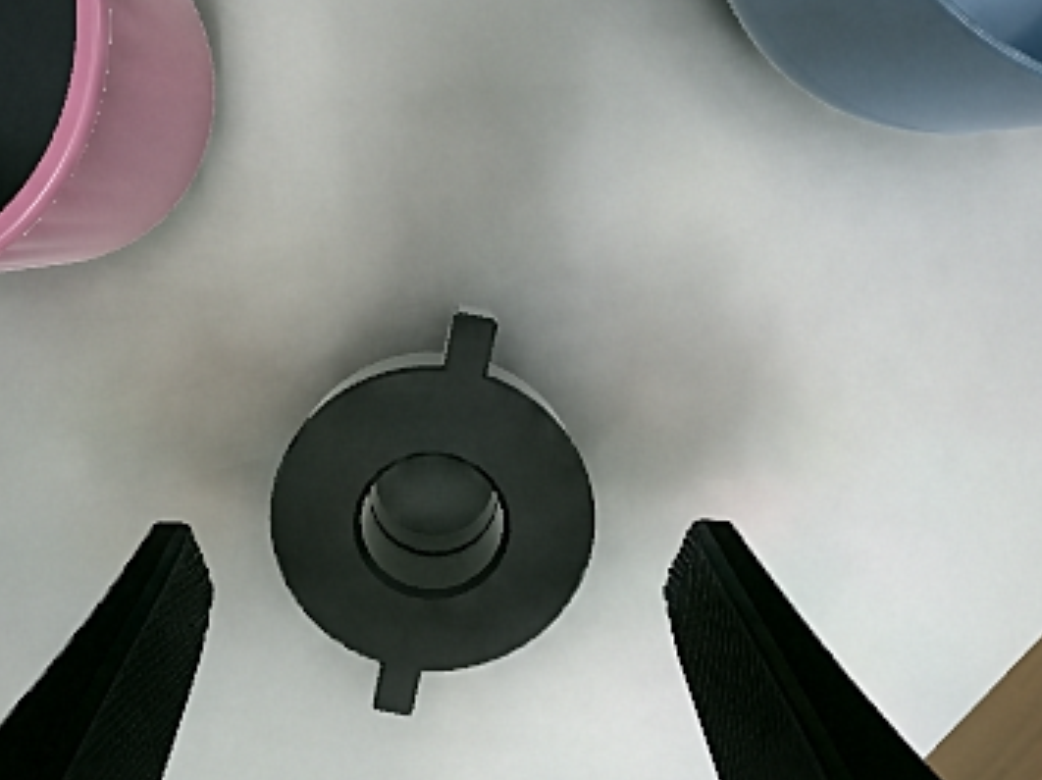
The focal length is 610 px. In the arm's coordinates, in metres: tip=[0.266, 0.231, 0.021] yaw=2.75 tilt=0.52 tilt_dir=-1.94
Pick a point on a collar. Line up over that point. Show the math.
Collar: at (322, 557)
Spot straight below the gripper: (444, 456)
Error right in the image ≈ -0.025 m
Error up in the image ≈ -0.013 m
Image right, in the arm's axes = (cos(yaw), sin(yaw)) = (cos(2.75), sin(2.75)) = (-0.924, 0.382)
Image up, in the arm's axes = (-sin(yaw), cos(yaw)) = (-0.382, -0.924)
Move = error right * image right + error up * image up = -0.025 * (-0.924, 0.382) + (-0.013) * (-0.382, -0.924) = (0.028, 0.002) m
Goal = tip + move = (0.266, 0.231) + (0.028, 0.002) = (0.294, 0.233) m
Length of the move = sqrt(0.028^2 + 0.002^2) = 0.028 m
Lined up before the move (within 0.02 m)? 0.028 >= 0.02, so no
